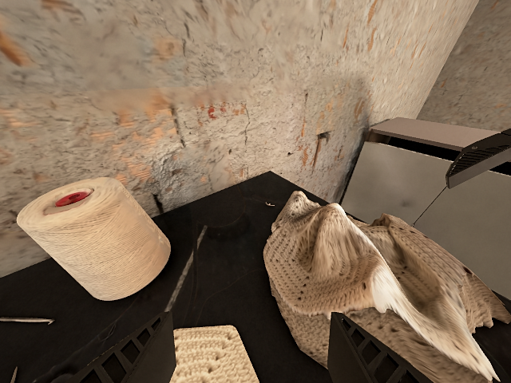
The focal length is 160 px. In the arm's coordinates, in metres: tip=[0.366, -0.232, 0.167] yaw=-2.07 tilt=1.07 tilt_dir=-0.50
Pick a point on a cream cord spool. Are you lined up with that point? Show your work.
Cream cord spool: pixel (77, 232)
Going straight down, the gripper lands at: (255, 373)
Error right in the picture ≈ -0.198 m
Error up in the picture ≈ 0.093 m
Picture right, in the arm's axes = (cos(yaw), sin(yaw)) = (cos(-2.07), sin(-2.07)) = (-0.479, -0.878)
Picture up, in the arm's axes = (-sin(yaw), cos(yaw)) = (0.878, -0.479)
Move = error right × picture right + error up × picture up = -0.198 × (-0.479, -0.878) + 0.093 × (0.878, -0.479) = (0.176, 0.129) m
Target = tip + move = (0.366, -0.232) + (0.176, 0.129) = (0.542, -0.103) m
Length of the move = √(0.176² + 0.129²) = 0.218 m
Lined up (within 0.02 m)? 0.218 ≥ 0.02, so no
